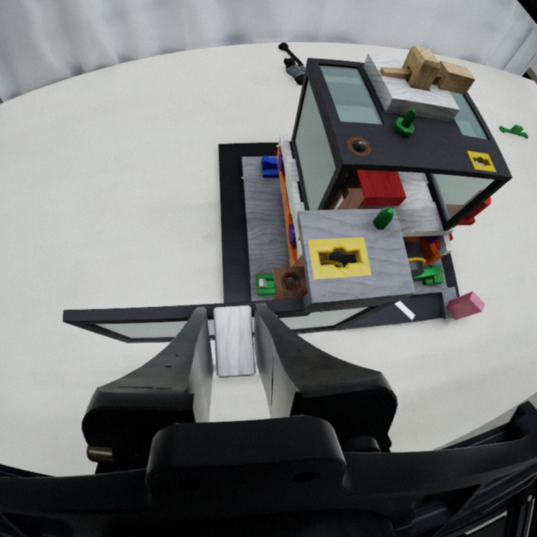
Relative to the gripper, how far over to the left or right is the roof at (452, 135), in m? Right: 0.160m.
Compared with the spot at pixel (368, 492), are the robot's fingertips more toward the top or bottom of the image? Top.
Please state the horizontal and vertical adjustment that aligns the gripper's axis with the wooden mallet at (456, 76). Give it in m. Right: 0.163m; up: 0.136m.
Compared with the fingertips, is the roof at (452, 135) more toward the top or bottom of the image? Top.
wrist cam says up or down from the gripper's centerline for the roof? Up.
